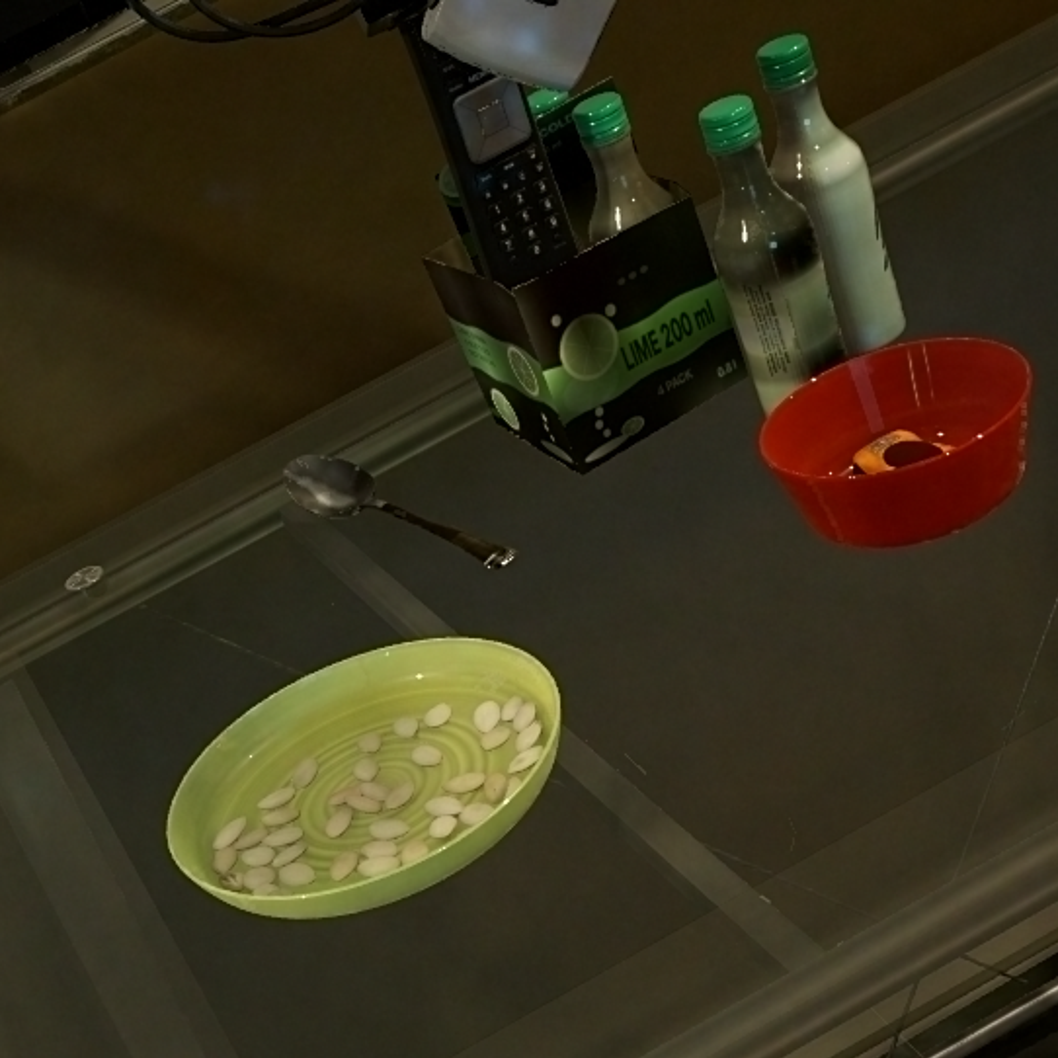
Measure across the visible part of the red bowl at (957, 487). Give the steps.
Actual span: about 10.6 cm
Edge pixels: (784, 485), (1028, 404)
Span in the image = sqrt((1028 - 784)^2 + (485 - 404)^2) = 257 px
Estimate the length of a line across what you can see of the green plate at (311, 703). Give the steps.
Actual span: about 18.3 cm
Edge pixels: (185, 872), (555, 687)
Span in the image = sqrt((555 - 185)^2 + (872 - 687)^2) = 414 px
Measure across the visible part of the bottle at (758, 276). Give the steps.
Actual span: about 4.7 cm
Edge pixels: (724, 287), (821, 256)
Span in the image = sqrt((821 - 724)^2 + (287 - 256)^2) = 102 px
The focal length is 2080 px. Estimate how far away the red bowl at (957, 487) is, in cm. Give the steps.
Depth = focal length * actual span / span in the image = 2080 * 10.6 / 257 = 85.8 cm
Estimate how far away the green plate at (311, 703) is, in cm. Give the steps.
Depth = focal length * actual span / span in the image = 2080 * 18.3 / 414 = 91.9 cm
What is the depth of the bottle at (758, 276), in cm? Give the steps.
Depth = focal length * actual span / span in the image = 2080 * 4.7 / 102 = 95.8 cm
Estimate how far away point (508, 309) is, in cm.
106.6
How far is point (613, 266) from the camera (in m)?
1.061
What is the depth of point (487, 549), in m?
1.072
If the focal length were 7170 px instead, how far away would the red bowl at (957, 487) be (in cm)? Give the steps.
Depth = focal length * actual span / span in the image = 7170 * 10.6 / 257 = 295.7 cm
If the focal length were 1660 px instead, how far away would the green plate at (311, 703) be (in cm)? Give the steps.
Depth = focal length * actual span / span in the image = 1660 * 18.3 / 414 = 73.4 cm
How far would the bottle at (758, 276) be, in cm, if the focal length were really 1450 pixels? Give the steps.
Depth = focal length * actual span / span in the image = 1450 * 4.7 / 102 = 66.8 cm
